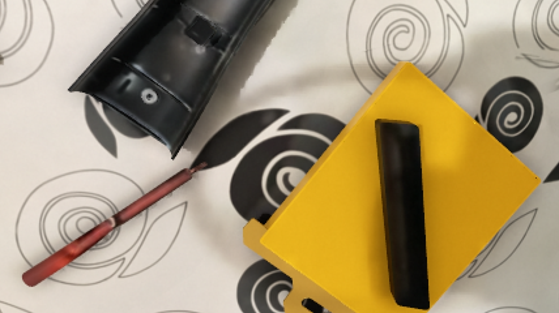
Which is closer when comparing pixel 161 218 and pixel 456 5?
pixel 456 5

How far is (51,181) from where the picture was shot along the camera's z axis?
24.2cm

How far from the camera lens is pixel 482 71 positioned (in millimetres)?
231

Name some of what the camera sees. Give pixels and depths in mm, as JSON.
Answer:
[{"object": "black plastic cover", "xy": [158, 86], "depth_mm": 224}, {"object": "yellow bit case", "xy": [459, 166], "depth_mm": 228}, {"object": "black case", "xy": [408, 205], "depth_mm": 221}]

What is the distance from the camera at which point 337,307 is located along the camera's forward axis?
0.246 metres

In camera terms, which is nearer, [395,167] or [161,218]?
[395,167]

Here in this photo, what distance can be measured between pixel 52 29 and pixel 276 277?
0.554 ft

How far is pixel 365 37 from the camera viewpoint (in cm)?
22.7

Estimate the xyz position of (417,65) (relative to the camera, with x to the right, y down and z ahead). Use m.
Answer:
(0.073, -0.048, 0.230)

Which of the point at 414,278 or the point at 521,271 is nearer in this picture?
the point at 414,278

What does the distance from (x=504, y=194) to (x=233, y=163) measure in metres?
0.149

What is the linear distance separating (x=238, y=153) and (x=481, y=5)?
0.149 metres

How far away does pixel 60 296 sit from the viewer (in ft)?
0.845

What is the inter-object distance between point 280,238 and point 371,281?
58mm

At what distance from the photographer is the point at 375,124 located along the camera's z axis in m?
0.220

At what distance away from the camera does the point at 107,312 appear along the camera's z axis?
10.25 inches

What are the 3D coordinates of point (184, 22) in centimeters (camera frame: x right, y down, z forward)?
(-4.4, -6.4, 22.2)

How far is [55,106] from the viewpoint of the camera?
234 millimetres
